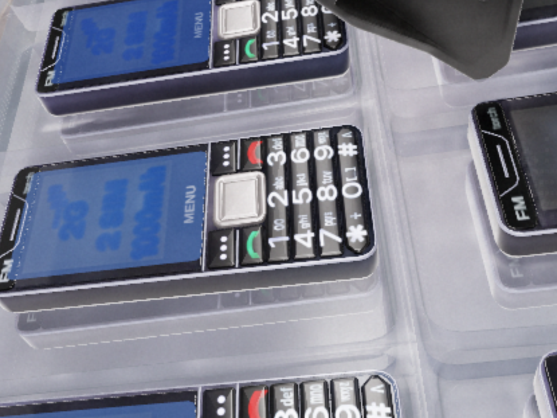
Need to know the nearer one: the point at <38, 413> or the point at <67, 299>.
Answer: the point at <38, 413>
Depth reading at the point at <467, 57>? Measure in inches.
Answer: 9.1 inches
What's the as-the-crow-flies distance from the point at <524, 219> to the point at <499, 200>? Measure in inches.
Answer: 0.3 inches
